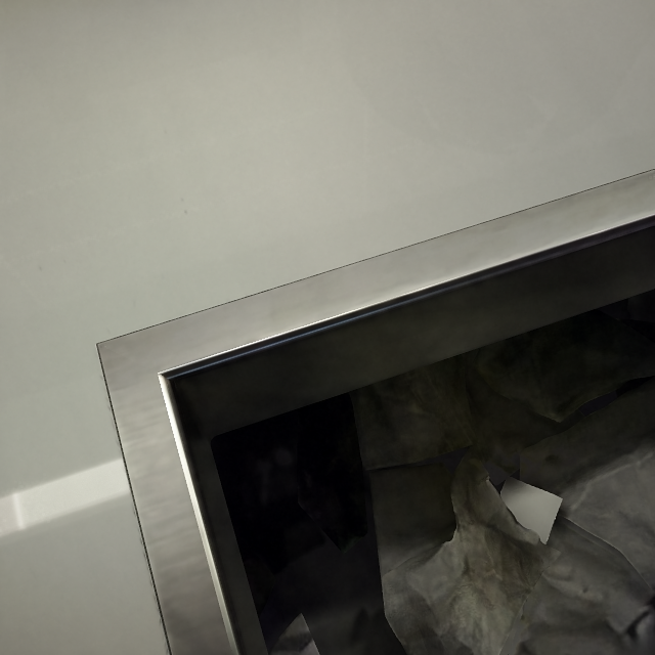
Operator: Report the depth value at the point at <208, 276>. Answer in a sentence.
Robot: Its depth is about 24.9cm.
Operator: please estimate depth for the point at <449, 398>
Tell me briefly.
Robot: 45.4cm, roughly.
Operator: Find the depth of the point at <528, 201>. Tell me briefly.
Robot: 25.8cm.
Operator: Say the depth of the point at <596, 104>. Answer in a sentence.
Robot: The camera is 27.3cm from the point at <596, 104>.
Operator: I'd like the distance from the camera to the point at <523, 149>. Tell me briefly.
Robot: Around 26.6cm.
